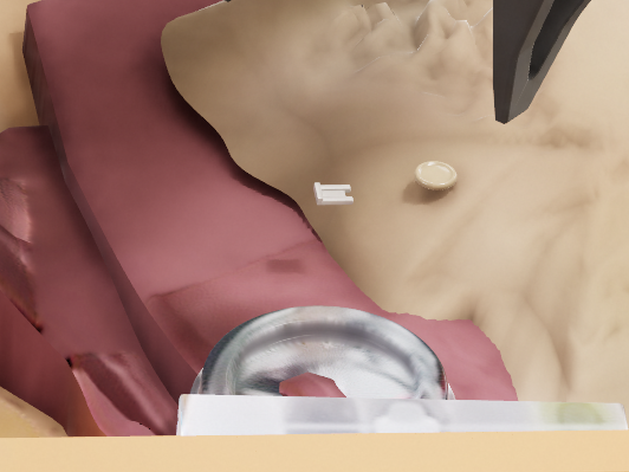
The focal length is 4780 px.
the maroon cloth located at (4, 199) distance from lens:
1.61 m.
the spot at (312, 105) depth:
1.62 m.
distance camera to the spot at (194, 192):
1.62 m.
depth reading for the spot at (24, 265):
1.57 m.
